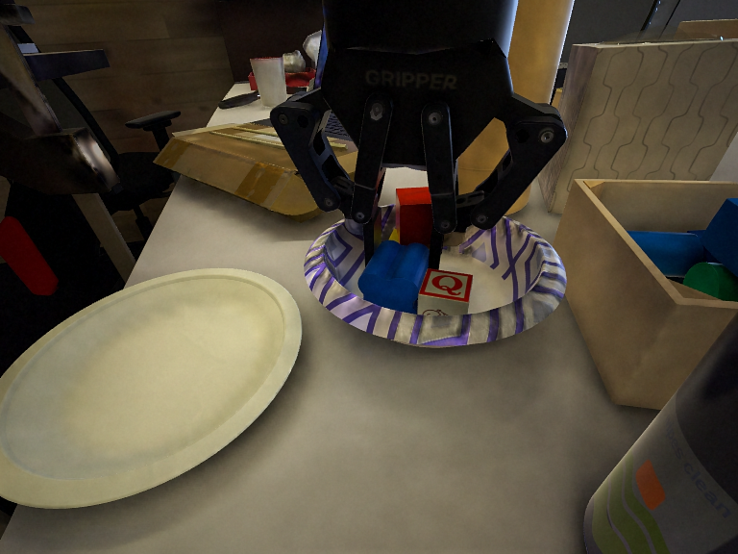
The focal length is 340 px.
Please tell me whether the spot at [164, 430] or the spot at [143, 164] is farther from the camera. -> The spot at [143, 164]
The spot at [424, 508] is it farther from camera than the white plate seen at [125, 435]? (yes/no) -> No
Is distance camera to the spot at [145, 475] smaller than 30 cm? (yes/no) -> Yes
What's the distance from my viewpoint to the spot at [13, 202], in centimetres? -> 24.6 cm
Estimate how far from the lens the spot at [512, 542] is. (in centimetres) -> 11.8 cm
If you stretched a string from the white plate seen at [125, 435] straight to the spot at [424, 508], how long would it be, in centimetres? -> 13.6 cm
